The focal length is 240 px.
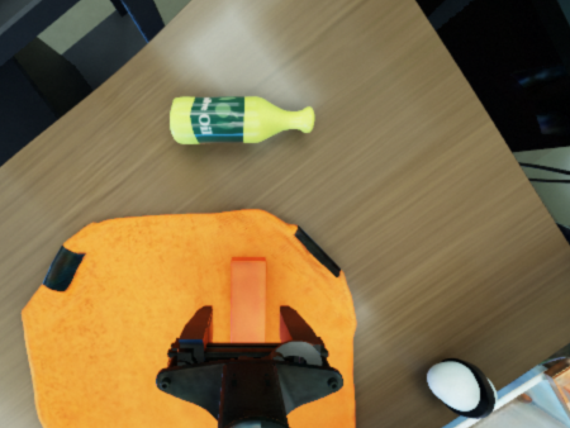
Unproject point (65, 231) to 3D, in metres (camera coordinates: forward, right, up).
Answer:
(0.176, -0.192, -0.015)

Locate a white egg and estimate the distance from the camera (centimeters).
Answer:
(469, 384), 21.7 centimeters

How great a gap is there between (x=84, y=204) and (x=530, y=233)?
15.11 inches

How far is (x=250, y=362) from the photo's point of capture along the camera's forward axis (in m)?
0.129

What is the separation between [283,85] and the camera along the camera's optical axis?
202mm

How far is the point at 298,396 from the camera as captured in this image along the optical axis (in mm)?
135

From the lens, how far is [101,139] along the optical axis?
176mm

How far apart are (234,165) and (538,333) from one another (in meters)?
0.309

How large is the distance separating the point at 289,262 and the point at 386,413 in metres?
0.172

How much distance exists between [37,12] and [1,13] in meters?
0.023

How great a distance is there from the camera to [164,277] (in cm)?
19.4

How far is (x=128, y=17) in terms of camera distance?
651 millimetres

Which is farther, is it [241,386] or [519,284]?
[519,284]

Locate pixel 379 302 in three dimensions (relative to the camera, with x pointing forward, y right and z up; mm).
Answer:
(235, 77, -78)

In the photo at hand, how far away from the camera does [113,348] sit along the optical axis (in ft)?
0.622

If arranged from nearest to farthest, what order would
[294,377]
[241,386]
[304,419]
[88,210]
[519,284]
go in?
[241,386] < [294,377] < [88,210] < [304,419] < [519,284]

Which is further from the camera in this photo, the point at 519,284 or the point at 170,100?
the point at 519,284

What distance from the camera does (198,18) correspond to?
0.606ft
